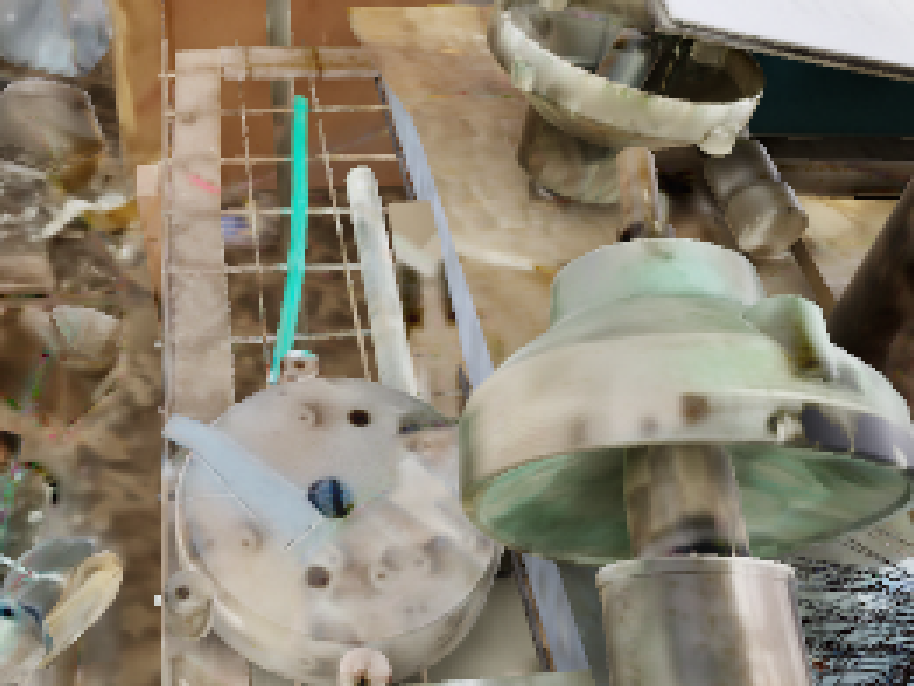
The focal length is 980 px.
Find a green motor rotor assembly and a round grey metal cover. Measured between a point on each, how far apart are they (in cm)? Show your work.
Green motor rotor assembly: pixel (667, 344), depth ≈ 30.0 cm
Round grey metal cover: pixel (390, 589), depth ≈ 40.4 cm
Offset in the image plane ≈ 12.9 cm
Depth offset = 40.4 - 30.0 = 10.4 cm
Total distance = √(offset in the image plane² + depth offset²) = √(12.9² + 10.4²) = 16.6 cm
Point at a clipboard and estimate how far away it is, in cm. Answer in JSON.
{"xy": [884, 22], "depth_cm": 54.7}
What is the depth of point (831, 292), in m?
0.524
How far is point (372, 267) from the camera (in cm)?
57.0
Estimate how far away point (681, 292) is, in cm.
34.3
